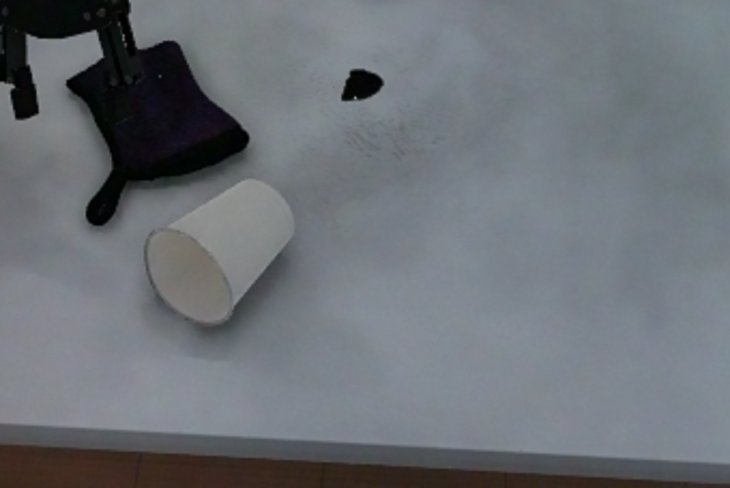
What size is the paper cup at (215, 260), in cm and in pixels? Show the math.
Real size ≈ 10.3 cm
Edge pixels: (158, 294), (294, 216)
Size in the image = √((294 − 158)² + (294 − 216)²) = 157 px
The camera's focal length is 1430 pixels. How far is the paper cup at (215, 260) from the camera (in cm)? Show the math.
Depth = focal length × real size ÷ size in the image = 1430 × 10.3 ÷ 157 = 93.8 cm
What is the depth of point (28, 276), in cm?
95.1
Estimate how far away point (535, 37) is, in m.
1.11
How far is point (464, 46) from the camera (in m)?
1.10
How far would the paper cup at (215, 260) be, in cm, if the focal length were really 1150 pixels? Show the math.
Depth = focal length × real size ÷ size in the image = 1150 × 10.3 ÷ 157 = 75.4 cm
